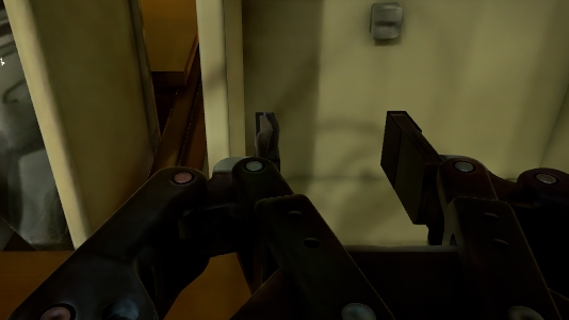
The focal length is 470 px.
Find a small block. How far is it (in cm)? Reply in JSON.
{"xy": [388, 28], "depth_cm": 37.3}
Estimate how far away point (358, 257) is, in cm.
9.3
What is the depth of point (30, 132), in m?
0.294
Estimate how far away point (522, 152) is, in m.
0.448
